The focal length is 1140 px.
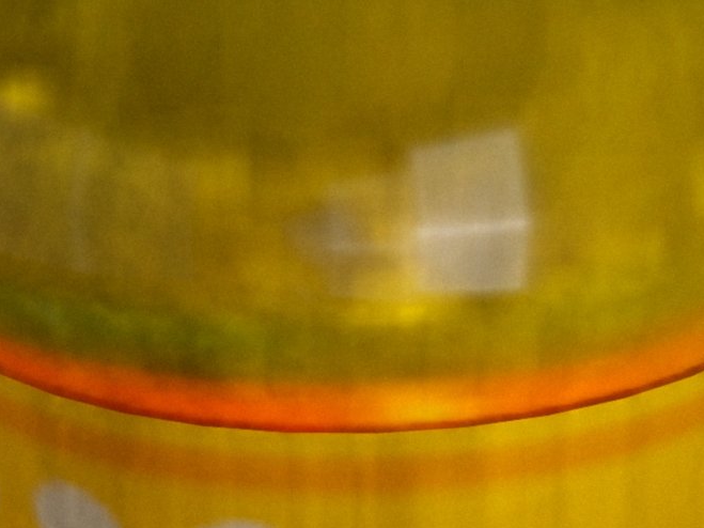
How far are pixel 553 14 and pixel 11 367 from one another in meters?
0.032

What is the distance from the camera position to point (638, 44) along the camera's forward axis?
4.7 centimetres

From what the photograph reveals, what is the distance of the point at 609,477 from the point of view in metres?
0.055

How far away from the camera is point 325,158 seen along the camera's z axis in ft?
0.150

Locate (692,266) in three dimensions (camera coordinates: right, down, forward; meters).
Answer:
(0.015, 0.000, 0.050)

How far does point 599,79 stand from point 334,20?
1.1cm

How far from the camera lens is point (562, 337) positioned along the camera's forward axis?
0.161 ft

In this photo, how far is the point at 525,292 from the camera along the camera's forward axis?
1.87 inches

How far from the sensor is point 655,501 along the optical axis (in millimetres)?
57

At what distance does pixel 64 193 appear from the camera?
49mm

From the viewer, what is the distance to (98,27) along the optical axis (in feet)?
0.157

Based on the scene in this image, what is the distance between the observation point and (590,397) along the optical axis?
0.174ft

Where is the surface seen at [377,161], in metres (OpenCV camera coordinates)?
(0.001, -0.004, 0.046)

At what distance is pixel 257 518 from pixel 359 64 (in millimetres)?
22

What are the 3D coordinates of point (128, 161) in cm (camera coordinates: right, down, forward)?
(-0.9, -0.4, 4.8)
